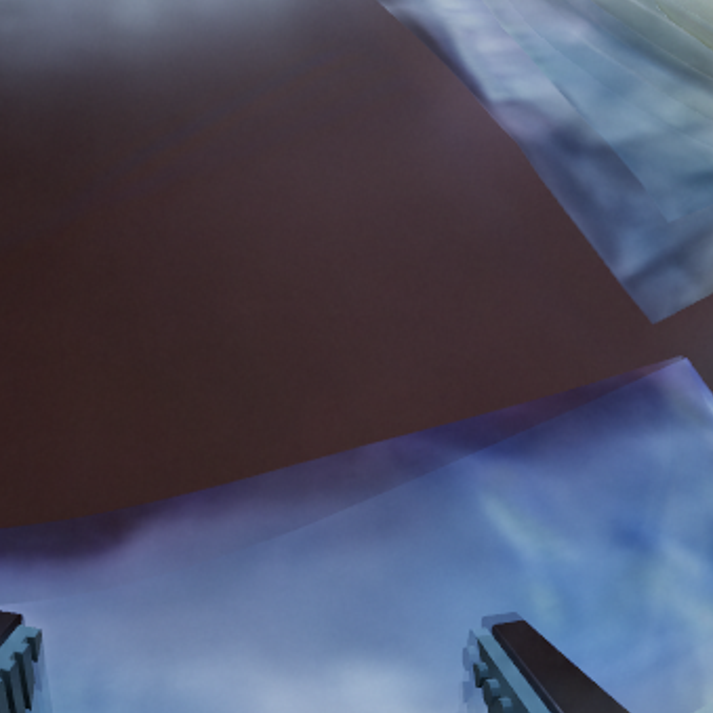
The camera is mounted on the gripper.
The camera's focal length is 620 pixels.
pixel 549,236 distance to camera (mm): 125
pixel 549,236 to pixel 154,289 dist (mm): 81
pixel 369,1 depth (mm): 159
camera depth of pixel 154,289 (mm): 109
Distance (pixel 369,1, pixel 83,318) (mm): 124
